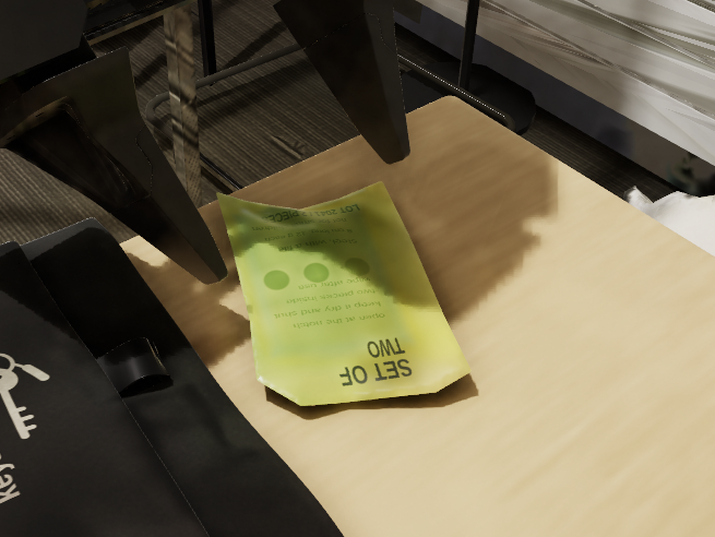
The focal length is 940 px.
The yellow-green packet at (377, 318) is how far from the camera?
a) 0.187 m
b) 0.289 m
b
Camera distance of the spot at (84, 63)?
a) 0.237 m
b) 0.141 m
a
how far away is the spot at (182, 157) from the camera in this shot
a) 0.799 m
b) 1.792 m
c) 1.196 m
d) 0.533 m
c
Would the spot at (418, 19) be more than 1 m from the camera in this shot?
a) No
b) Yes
b
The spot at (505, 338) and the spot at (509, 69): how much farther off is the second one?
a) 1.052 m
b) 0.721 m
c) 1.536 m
c
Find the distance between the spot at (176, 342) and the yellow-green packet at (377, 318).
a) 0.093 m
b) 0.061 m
b
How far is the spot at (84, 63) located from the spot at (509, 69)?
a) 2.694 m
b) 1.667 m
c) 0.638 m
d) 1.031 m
b
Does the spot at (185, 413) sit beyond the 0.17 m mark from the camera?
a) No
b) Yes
b
